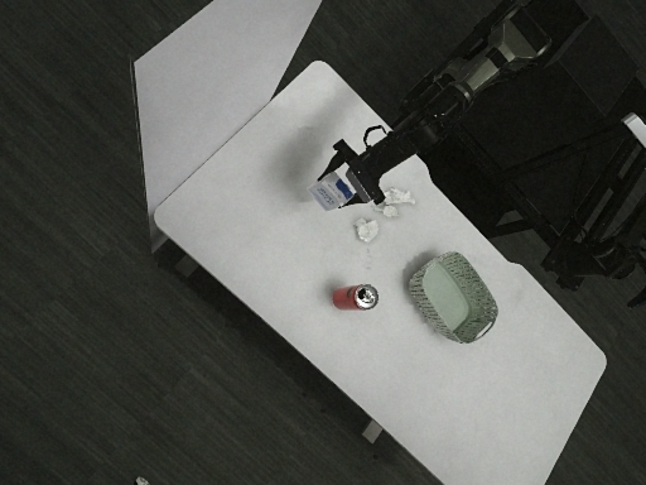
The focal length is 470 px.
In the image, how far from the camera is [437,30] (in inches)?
90.01

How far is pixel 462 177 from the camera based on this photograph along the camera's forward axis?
66.70 inches

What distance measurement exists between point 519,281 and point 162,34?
159.1cm

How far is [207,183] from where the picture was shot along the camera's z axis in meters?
1.057

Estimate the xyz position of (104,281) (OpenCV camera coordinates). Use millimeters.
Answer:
(-769, 135, 1635)

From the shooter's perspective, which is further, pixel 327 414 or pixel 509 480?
pixel 327 414

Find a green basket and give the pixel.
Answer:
(435, 294)

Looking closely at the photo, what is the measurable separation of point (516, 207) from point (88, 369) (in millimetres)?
1484

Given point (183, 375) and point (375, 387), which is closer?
point (375, 387)

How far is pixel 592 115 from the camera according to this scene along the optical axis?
145.0 cm

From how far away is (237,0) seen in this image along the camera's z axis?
0.479m

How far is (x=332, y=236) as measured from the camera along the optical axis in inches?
44.87

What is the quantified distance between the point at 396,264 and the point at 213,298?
0.836 metres

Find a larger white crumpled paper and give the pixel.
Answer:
[393,193]

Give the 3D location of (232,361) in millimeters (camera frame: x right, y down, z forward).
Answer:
(-337, 446, 1740)

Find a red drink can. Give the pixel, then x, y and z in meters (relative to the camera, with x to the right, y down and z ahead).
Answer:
[346, 294], at (0.052, 0.116, 1.027)

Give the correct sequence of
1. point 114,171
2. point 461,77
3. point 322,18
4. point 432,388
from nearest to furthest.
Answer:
1. point 461,77
2. point 432,388
3. point 114,171
4. point 322,18

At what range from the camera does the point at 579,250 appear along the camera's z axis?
129.0cm

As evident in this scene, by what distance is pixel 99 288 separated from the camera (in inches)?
64.02

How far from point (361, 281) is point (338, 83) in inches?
20.16
